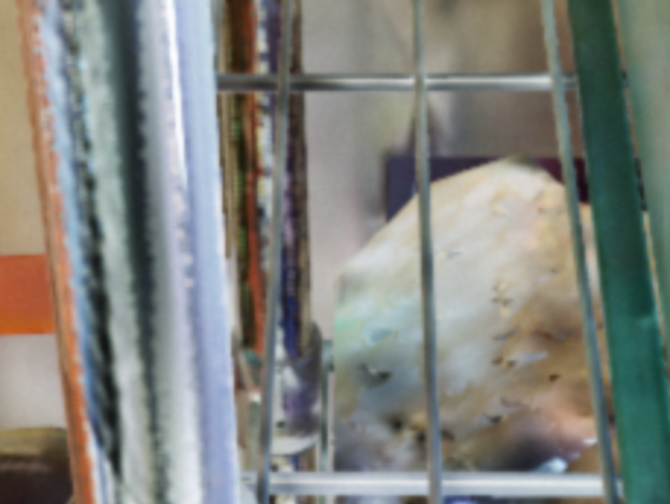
Input: Of pixel (86, 344) and pixel (422, 429), which one is farther from the camera?
Output: Pixel (422, 429)
Input: Which is closer: pixel (592, 130), pixel (495, 309)?
Output: Pixel (592, 130)
Input: I wonder if pixel (653, 499) is further away from the camera than pixel (194, 356).
Output: Yes
Input: Depth of pixel (203, 262) from the viewer?
Output: 32.0 cm
